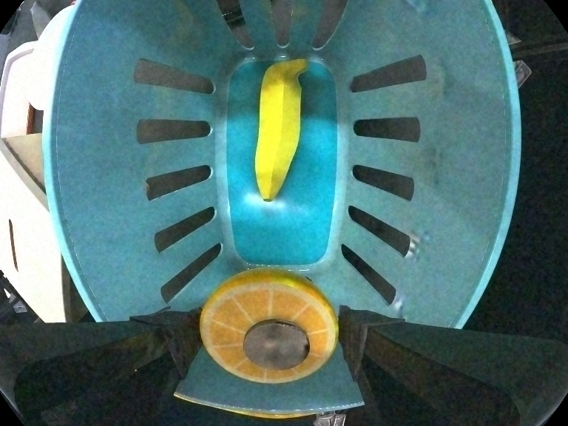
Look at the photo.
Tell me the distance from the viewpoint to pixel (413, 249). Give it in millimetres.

113 mm.

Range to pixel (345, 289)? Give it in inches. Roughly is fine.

7 in.

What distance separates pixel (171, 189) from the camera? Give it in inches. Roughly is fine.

8 in.

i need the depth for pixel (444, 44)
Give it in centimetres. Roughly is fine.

6 cm.

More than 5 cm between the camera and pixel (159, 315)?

Yes.

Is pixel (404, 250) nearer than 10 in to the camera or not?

Yes.

